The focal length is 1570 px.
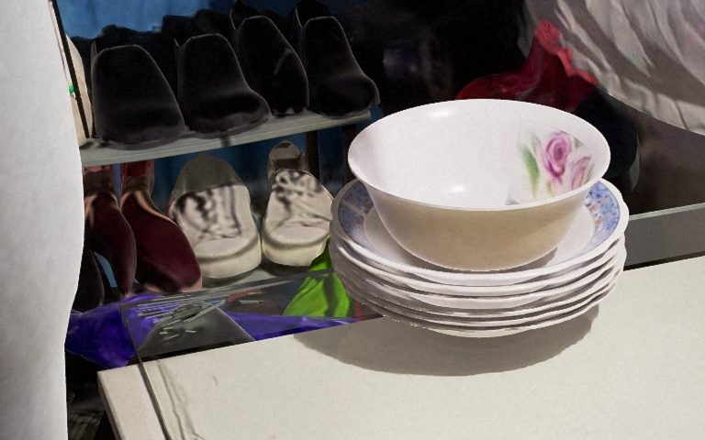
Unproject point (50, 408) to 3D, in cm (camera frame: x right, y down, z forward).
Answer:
(-9.1, 5.7, 47.5)

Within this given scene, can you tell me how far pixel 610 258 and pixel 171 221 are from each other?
2.891 feet

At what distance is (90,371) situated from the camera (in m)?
1.97

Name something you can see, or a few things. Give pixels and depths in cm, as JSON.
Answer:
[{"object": "black shoe", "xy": [233, 102], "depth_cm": 179.5}, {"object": "maroon shoe", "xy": [176, 270], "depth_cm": 184.4}, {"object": "white bowl", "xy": [495, 173], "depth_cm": 119.4}]

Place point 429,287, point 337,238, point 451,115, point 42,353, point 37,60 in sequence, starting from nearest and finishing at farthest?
point 37,60 < point 42,353 < point 429,287 < point 337,238 < point 451,115

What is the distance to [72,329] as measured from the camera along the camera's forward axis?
60.01 inches

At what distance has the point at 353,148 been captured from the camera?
3.704ft

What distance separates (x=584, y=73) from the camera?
5.383ft

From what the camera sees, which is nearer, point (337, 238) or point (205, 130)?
point (337, 238)

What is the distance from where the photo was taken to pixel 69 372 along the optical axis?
196.4 cm

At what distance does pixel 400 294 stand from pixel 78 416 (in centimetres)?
45.4

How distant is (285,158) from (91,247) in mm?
334

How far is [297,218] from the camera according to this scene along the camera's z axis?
6.334 ft

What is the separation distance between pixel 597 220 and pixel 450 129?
0.14m

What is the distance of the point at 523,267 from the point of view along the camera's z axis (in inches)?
44.18

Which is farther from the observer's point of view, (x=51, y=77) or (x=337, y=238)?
(x=337, y=238)

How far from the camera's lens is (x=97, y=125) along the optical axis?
181.8cm

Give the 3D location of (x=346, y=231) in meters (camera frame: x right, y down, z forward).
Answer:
(-0.004, 0.008, 1.111)
